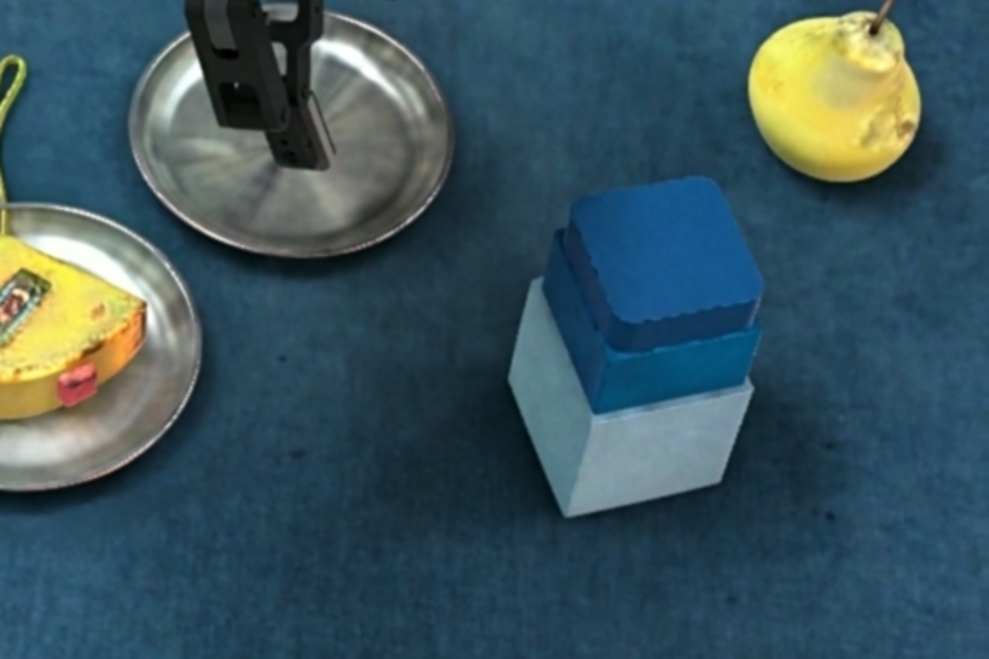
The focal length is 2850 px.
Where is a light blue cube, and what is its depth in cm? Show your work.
Position in the image: (649, 459)
Opposite edges: (508, 375), (720, 476)
Size in the image = √((720 - 508)² + (476 - 375)²) = 235 px
Real size ≈ 9.4 cm
Depth = focal length · real size / size in the image = 2850 · 9.4 / 235 = 114.0 cm
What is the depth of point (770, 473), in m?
1.14
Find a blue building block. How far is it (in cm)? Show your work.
Position in the image: (650, 263)
Opposite edges: (632, 187), (675, 399)
Size in the image = √((675 - 632)² + (399 - 187)²) = 216 px
Real size ≈ 8.2 cm
Depth = focal length · real size / size in the image = 2850 · 8.2 / 216 = 108.2 cm
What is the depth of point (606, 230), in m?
1.05
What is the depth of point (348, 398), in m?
1.14
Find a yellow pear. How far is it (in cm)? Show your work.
Position in the image: (858, 73)
Opposite edges: (814, 19), (869, 176)
Size in the image = √((869 - 814)² + (176 - 19)²) = 166 px
Real size ≈ 7.1 cm
Depth = focal length · real size / size in the image = 2850 · 7.1 / 166 = 121.9 cm
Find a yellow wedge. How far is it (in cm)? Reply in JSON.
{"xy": [19, 343], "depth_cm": 110.0}
